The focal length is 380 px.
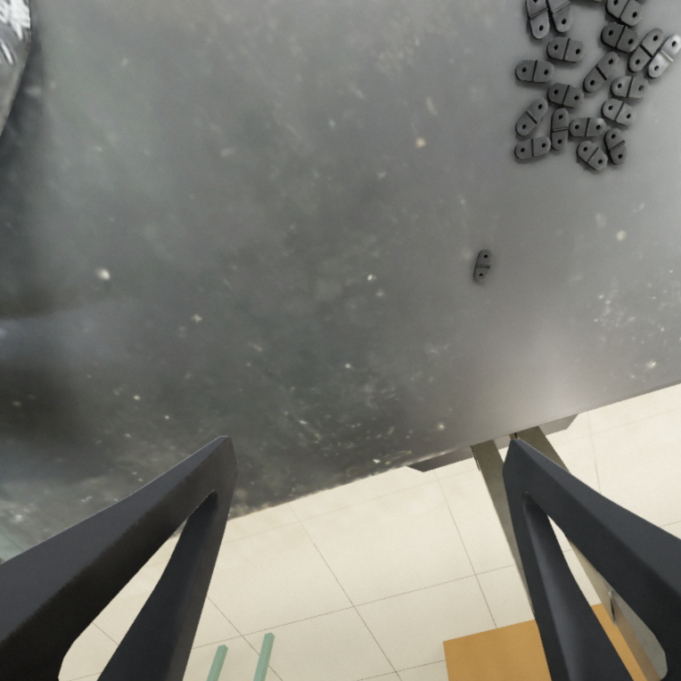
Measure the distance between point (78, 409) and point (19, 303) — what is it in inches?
3.58

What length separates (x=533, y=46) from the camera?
0.722ft

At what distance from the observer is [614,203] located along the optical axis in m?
0.242

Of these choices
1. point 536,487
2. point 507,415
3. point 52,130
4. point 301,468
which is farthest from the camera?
point 301,468

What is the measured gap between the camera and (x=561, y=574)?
8.2 centimetres

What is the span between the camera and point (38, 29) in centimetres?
24.8

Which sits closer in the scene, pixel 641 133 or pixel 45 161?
pixel 641 133

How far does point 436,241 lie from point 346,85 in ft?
0.349

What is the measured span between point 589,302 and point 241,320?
26.3 centimetres

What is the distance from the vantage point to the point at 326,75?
0.238 metres

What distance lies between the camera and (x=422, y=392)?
306mm

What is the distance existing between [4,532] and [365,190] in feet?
1.555

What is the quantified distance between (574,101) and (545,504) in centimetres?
25.0

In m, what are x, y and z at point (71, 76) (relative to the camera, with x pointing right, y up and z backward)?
(-0.152, 0.151, -0.254)

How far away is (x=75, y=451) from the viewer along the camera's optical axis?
1.171 feet

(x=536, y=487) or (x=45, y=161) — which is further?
(x=45, y=161)

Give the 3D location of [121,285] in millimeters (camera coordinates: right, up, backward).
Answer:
(-153, 36, -297)

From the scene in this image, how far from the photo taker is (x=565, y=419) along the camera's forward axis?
1.092 m

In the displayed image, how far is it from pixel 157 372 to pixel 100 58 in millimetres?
200

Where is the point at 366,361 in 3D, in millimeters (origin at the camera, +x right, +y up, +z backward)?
(24, -19, -301)

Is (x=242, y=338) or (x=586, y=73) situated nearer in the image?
(x=586, y=73)

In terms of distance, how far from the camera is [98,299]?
0.303 m

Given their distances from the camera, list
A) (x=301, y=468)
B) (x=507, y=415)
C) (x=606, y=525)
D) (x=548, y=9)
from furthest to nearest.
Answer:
(x=301, y=468) > (x=507, y=415) > (x=548, y=9) > (x=606, y=525)
